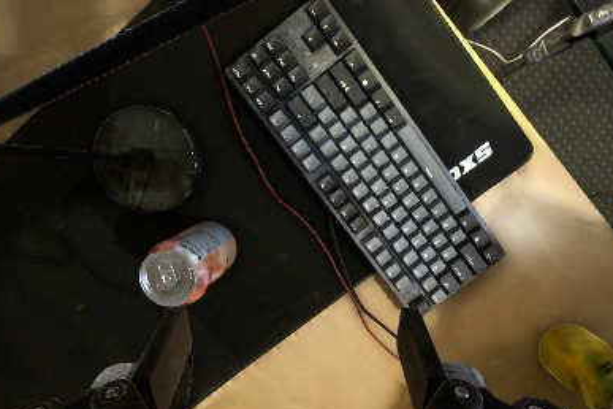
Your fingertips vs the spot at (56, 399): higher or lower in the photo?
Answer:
Higher.
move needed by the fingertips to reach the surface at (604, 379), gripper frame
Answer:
295 mm right / 191 mm down / 126 mm forward.
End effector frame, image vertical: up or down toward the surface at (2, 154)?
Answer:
Up.
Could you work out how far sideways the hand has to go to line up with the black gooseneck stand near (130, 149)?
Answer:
195 mm left.
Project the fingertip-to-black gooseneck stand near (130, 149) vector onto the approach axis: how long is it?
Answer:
Approximately 282 mm.
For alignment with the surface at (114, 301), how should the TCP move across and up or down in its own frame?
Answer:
243 mm left / 194 mm down.
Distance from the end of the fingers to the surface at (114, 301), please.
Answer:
Approximately 399 mm.
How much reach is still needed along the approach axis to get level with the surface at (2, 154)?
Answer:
Approximately 77 mm.
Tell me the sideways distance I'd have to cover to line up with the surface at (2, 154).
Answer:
169 mm left.
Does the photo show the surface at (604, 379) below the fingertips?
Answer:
Yes.
